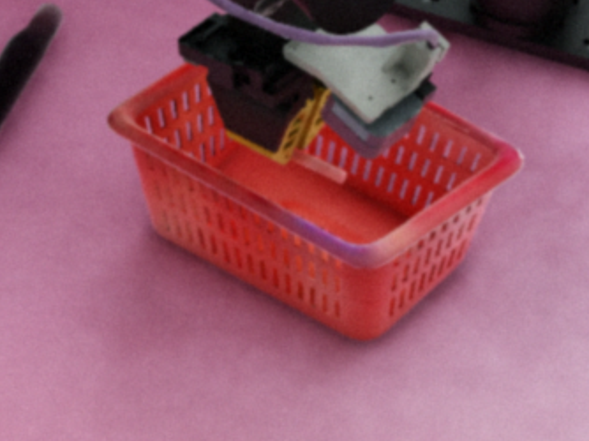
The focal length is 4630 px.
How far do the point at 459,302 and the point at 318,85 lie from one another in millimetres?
166

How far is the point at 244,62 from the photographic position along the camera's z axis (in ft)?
8.458

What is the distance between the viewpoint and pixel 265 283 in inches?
105.68

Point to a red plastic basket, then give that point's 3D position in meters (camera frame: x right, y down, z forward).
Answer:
[350, 226], at (0.033, 0.004, 2.736)

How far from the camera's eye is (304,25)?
2.578m

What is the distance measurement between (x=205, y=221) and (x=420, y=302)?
0.134 m

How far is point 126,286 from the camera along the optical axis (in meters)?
2.694

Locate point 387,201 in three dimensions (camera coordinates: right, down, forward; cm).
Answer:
(5.5, -1.1, 274.8)

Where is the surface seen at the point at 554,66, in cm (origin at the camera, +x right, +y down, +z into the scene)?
(16.1, -9.5, 285.5)

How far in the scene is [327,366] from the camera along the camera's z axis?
2.650 metres

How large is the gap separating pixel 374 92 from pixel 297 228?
9.6 cm

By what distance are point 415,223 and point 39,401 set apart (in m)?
0.236

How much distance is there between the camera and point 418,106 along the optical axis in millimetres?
2570

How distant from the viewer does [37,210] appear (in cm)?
274.0

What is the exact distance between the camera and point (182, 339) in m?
2.663
